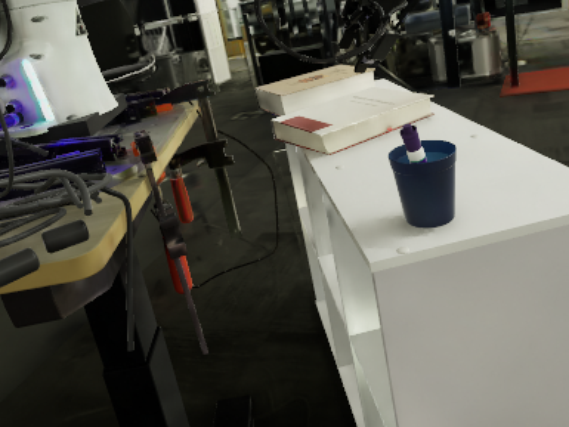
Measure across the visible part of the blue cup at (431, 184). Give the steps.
Physical span: about 6.3 cm
Opposite edges: (396, 184), (455, 184)
Span in pixels = 455 - 396 = 59 px
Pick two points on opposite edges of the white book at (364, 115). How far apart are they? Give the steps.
Physical span: about 28.4 cm
Opposite edges: (285, 142), (432, 94)
Span in pixels = sqrt((432 - 285)^2 + (142 - 94)^2) = 155 px
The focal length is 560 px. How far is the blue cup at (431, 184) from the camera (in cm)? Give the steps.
Depth = focal length * physical span / span in pixels = 560 * 6.3 / 59 = 59.8 cm
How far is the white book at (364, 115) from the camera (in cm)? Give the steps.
Depth = focal length * physical span / span in pixels = 560 * 28.4 / 155 = 102.6 cm
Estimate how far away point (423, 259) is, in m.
0.585
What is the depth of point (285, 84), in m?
1.338
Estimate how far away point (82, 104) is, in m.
0.679
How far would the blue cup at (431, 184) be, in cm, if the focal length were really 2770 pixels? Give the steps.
Depth = focal length * physical span / span in pixels = 2770 * 6.3 / 59 = 295.8 cm
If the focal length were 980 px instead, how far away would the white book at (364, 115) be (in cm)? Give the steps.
Depth = focal length * physical span / span in pixels = 980 * 28.4 / 155 = 179.6 cm
